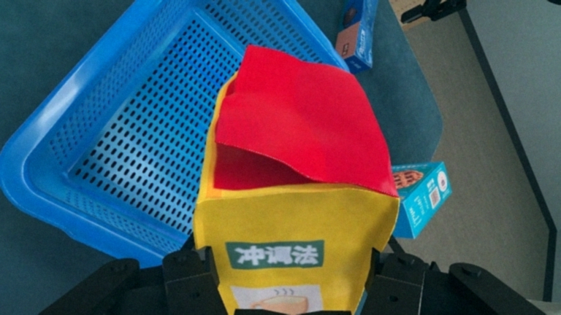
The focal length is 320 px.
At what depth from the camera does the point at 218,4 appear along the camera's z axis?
1.520 feet

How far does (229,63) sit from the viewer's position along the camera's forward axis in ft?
1.484

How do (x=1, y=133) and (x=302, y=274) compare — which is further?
(x=1, y=133)

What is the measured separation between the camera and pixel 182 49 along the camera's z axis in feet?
1.369

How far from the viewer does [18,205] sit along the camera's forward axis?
210 mm

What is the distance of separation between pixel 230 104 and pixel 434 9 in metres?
0.594

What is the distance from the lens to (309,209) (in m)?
0.105

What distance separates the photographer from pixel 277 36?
44.1 cm

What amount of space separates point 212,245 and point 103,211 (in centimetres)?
23.5

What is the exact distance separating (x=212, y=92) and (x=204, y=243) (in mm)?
338

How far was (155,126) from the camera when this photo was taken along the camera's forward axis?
0.375 metres

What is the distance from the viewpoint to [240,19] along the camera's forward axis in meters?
0.432

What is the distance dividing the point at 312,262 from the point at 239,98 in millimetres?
71

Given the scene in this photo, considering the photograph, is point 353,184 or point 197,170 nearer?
point 353,184

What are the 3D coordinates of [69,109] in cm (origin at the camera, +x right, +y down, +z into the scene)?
(-15.6, -3.6, 23.6)

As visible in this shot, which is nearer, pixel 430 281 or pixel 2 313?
pixel 430 281

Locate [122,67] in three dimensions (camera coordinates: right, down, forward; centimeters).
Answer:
(-15.1, -8.6, 30.7)
